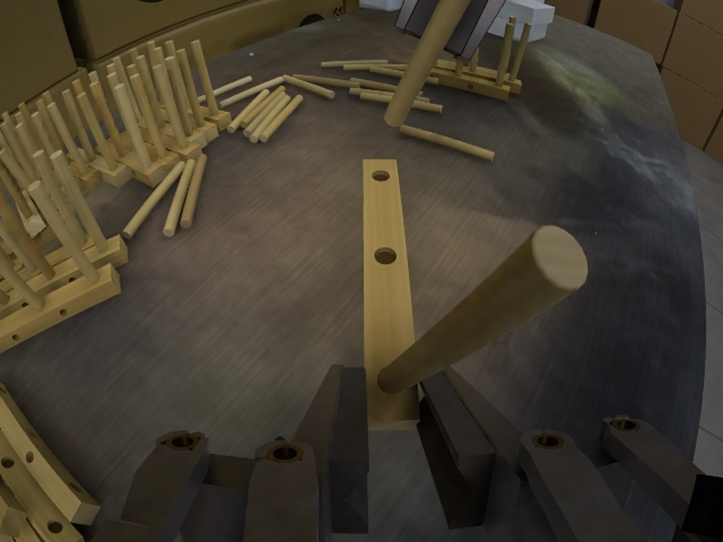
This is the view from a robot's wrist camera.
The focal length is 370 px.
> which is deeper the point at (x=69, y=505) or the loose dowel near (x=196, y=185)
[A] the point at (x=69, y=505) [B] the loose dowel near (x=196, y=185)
[B]
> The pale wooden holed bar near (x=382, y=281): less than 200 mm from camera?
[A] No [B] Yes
[B]
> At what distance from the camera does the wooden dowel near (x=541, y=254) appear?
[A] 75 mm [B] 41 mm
[B]
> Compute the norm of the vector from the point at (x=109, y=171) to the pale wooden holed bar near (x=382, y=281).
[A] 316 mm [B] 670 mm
[A]
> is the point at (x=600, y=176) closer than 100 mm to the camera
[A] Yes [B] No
[B]
